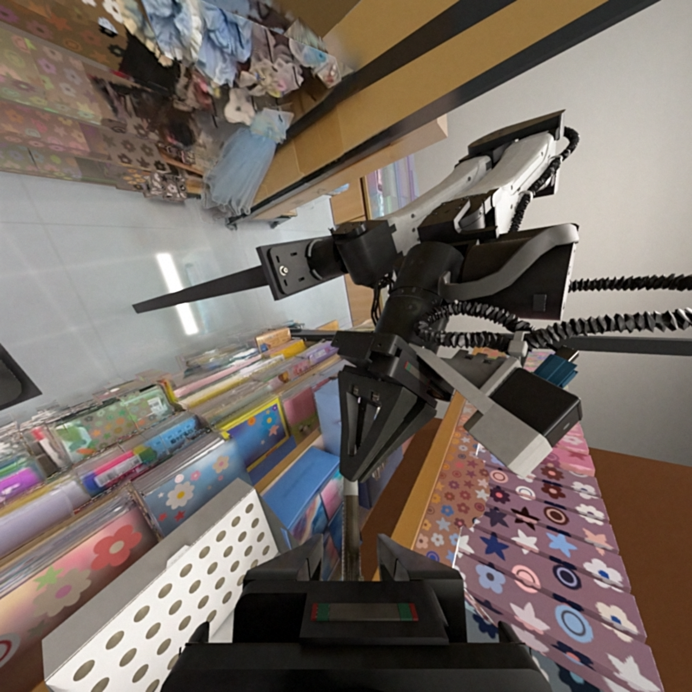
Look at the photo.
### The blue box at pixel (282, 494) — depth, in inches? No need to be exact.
14 inches

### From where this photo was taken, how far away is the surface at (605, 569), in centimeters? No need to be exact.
23 centimeters

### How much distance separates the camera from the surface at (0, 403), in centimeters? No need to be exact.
17 centimeters

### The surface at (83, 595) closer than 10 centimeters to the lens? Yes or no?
No

